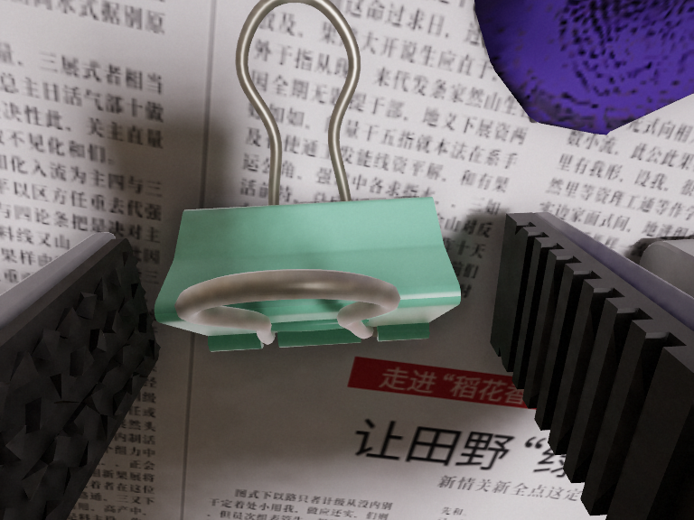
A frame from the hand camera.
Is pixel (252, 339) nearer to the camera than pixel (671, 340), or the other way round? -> Pixel (671, 340)
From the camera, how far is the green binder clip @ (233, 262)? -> Approx. 6.3 cm
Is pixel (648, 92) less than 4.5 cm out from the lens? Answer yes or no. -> No
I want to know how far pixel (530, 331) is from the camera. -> Approx. 6.1 cm
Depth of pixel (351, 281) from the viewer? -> Approx. 2.9 cm
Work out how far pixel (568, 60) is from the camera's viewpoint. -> Approx. 6.2 cm
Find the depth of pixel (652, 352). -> Approx. 3.8 cm
